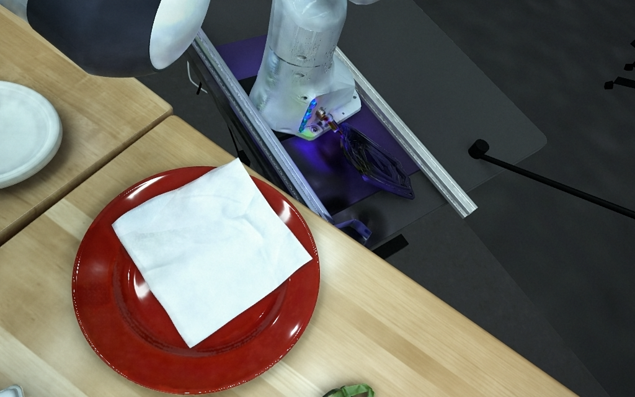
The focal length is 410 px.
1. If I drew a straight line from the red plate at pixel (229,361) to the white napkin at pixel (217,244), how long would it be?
Around 13.4cm.
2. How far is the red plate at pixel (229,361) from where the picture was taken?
Around 41.3cm.
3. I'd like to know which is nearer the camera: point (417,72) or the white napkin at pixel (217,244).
The white napkin at pixel (217,244).
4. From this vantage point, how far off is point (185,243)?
Around 47.6cm.
